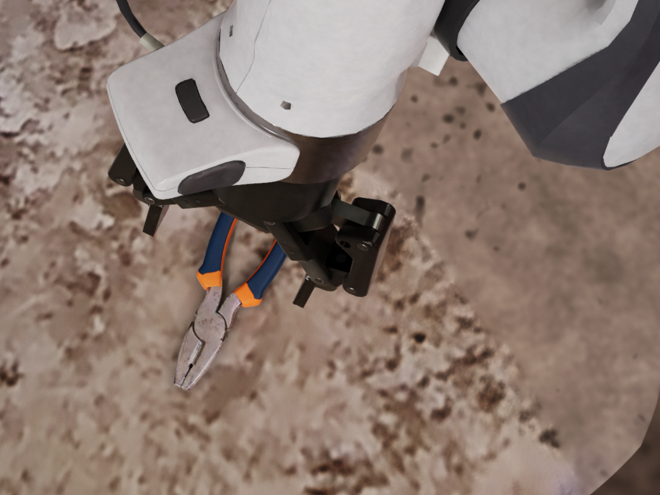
From the viewpoint of this photo, the spot at (426,398) is 1.4 m away.
From the viewpoint of this photo, the spot at (359,227) is 1.0 m away.
From the viewpoint of this photo, the spot at (404,426) is 1.4 m away.
From the viewpoint of this photo, the spot at (518,228) is 1.4 m away.
From the viewpoint of this photo, the spot at (258,472) is 1.3 m away.
From the viewpoint of this photo, the spot at (572,17) is 0.8 m away.
Looking through the camera, the spot at (399,377) is about 1.4 m away.
